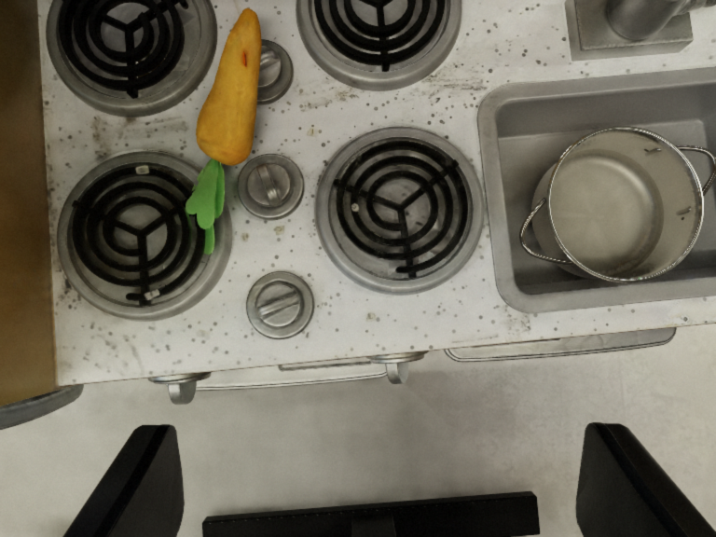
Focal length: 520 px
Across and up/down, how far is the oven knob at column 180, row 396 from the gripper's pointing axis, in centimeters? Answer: left by 15.5 / down by 16.7
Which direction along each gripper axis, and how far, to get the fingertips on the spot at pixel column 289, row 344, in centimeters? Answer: left by 5.8 / down by 11.2 / forward by 28.4
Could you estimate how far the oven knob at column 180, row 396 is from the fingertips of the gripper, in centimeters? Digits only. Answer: 37.6
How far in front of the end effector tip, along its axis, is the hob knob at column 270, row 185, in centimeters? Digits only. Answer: 30.8
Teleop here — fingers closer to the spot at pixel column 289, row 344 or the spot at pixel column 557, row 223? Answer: spot at pixel column 289, row 344
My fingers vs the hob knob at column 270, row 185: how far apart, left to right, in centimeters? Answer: left by 7.1
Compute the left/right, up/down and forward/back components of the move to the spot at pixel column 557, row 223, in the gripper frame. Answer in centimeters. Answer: right by 18.1 / down by 3.6 / forward by 38.3
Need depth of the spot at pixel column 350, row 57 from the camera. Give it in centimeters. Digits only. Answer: 41.6
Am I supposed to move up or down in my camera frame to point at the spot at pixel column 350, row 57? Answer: up
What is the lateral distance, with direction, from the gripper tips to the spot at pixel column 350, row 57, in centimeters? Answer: left by 1.1
